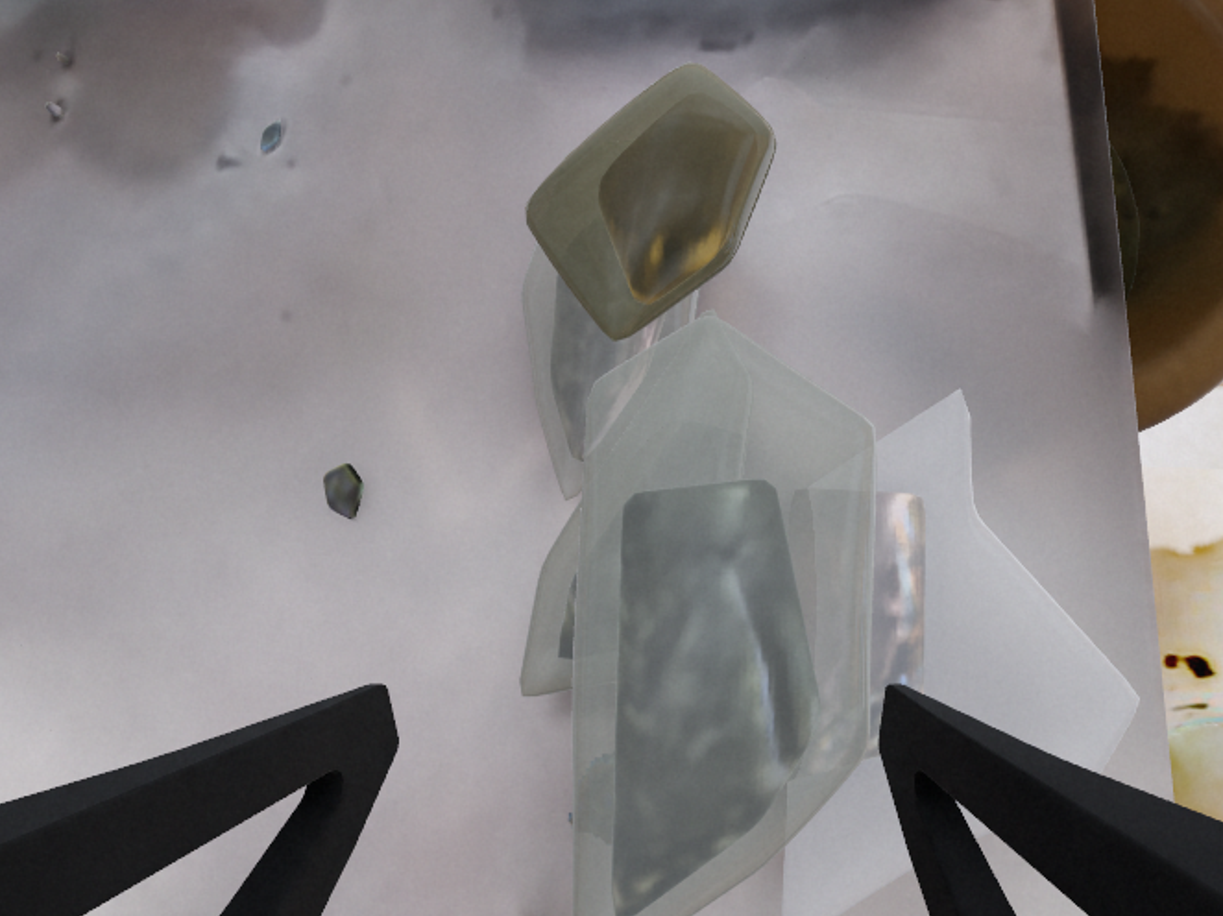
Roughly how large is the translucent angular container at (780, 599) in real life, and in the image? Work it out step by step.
Actual span ≈ 14.7 cm
Edges: (715, 898), (731, 327)
Span in pixels = √((731 - 715)² + (898 - 327)²) = 571 px
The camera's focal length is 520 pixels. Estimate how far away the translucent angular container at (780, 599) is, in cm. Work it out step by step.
Distance from the camera = focal length · actual span / span in pixels = 520 · 14.7 / 571 = 13.4 cm
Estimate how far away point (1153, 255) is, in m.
0.357
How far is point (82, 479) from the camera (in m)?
0.190
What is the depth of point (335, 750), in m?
0.079
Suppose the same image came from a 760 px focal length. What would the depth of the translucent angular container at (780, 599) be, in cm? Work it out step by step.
Distance from the camera = focal length · actual span / span in pixels = 760 · 14.7 / 571 = 19.6 cm
